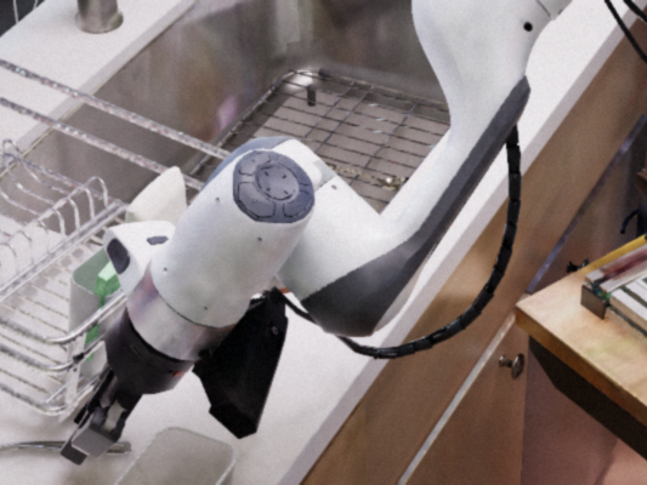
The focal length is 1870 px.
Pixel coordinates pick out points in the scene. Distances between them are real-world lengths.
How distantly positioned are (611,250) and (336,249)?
43.50 inches

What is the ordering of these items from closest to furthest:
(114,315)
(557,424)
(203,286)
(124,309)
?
(203,286) < (124,309) < (114,315) < (557,424)

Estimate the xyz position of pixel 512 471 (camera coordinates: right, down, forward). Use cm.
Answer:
(24.1, 29.2, 238.3)

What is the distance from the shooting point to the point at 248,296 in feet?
4.825

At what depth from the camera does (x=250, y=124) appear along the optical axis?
245.6 cm

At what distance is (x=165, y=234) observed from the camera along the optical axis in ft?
5.107

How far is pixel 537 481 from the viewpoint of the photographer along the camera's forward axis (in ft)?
8.247

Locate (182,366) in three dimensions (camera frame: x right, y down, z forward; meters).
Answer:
(-0.115, 0.102, 1.533)

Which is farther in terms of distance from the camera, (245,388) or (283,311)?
(283,311)

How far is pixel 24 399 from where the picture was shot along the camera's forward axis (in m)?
1.680

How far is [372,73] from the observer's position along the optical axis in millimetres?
2548

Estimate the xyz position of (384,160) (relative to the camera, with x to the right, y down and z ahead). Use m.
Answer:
(0.077, -0.104, 2.383)

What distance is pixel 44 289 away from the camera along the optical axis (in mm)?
1814

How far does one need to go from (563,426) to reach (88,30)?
0.860 metres

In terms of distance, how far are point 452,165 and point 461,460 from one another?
73.9cm

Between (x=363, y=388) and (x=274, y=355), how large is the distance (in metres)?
0.205

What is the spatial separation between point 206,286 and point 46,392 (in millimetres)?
305

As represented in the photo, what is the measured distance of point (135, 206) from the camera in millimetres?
1682

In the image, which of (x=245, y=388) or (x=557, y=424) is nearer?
(x=245, y=388)

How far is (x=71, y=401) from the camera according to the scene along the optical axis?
1.679 meters

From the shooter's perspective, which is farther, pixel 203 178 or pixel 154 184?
pixel 203 178

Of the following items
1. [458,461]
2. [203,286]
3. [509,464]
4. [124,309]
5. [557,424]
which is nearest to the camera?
[203,286]
